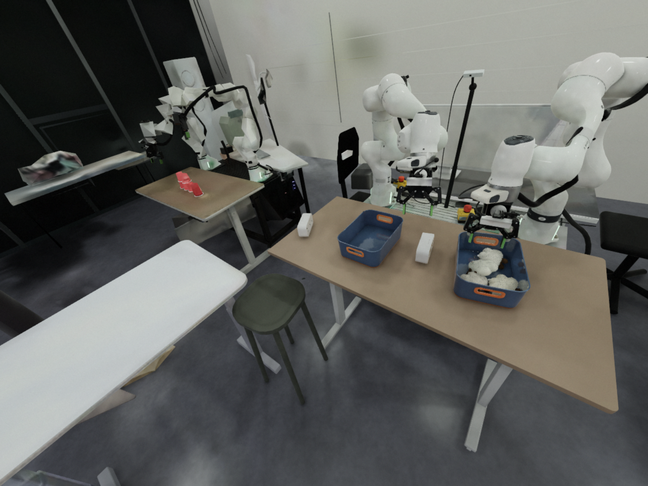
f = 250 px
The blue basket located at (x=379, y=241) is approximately 215mm in width.
